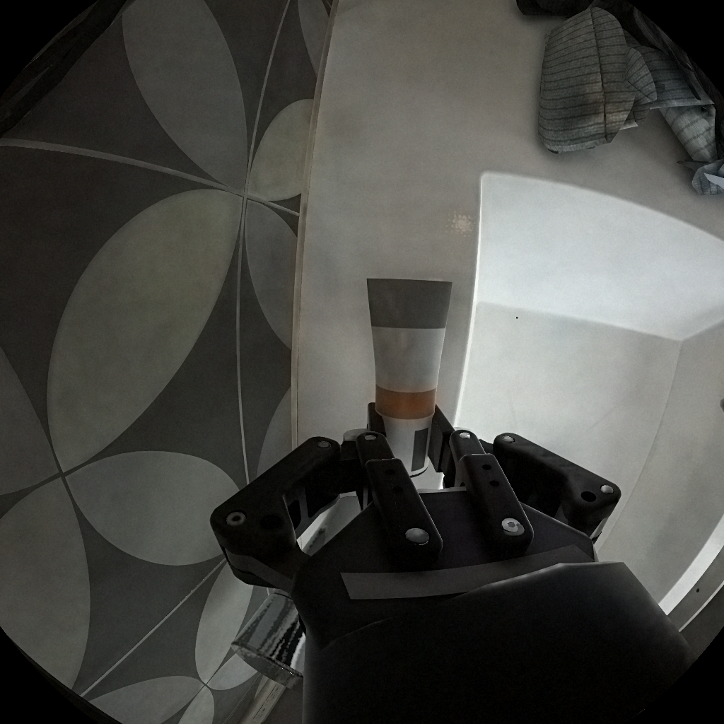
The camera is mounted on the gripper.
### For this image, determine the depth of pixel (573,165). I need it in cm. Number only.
13.7

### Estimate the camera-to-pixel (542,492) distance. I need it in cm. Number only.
9.9

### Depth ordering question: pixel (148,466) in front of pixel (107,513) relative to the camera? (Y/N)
N

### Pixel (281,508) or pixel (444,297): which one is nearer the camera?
pixel (281,508)

